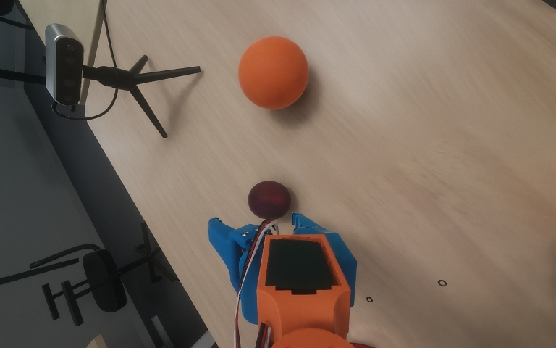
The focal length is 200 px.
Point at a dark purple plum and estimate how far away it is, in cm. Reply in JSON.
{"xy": [271, 204], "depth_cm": 23.2}
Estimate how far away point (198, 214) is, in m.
0.37
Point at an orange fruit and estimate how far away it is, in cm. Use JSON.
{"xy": [266, 58], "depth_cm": 18.1}
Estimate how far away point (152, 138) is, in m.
0.41
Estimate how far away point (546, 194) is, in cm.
15.8
